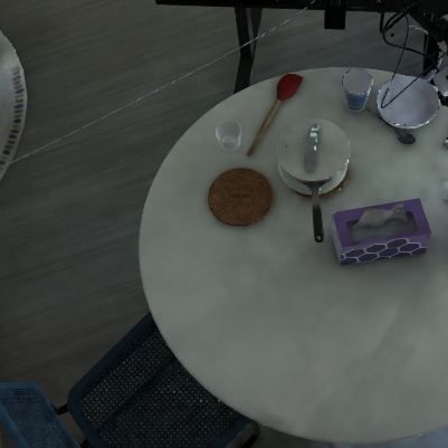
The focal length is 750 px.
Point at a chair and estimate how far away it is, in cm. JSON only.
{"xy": [142, 334], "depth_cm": 237.4}
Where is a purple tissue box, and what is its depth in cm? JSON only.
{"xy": [382, 222], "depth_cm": 197.3}
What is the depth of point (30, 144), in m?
3.366
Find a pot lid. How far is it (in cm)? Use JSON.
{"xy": [327, 154], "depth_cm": 207.6}
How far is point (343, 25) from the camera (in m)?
2.502
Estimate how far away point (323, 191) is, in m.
2.117
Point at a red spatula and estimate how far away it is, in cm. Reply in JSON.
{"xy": [285, 83], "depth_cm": 235.4}
